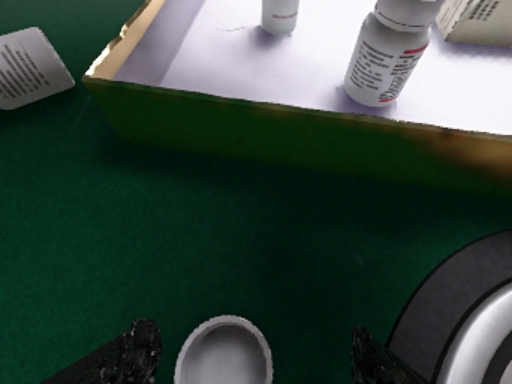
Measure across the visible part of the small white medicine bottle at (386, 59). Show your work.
Real size: about 4.3 cm
Opposite edges: (371, 106), (396, 30)
Size in pixels = sqrt((396 - 371)^2 + (106 - 30)^2) = 80 px
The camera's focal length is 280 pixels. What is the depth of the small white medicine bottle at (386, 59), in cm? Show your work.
Distance = focal length * real size / size in pixels = 280 * 4.3 / 80 = 15.1 cm
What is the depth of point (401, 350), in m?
0.106
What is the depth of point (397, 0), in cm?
12.5
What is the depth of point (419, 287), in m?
0.119
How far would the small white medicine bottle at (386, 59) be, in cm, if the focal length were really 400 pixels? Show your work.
Distance = focal length * real size / size in pixels = 400 * 4.3 / 80 = 21.5 cm
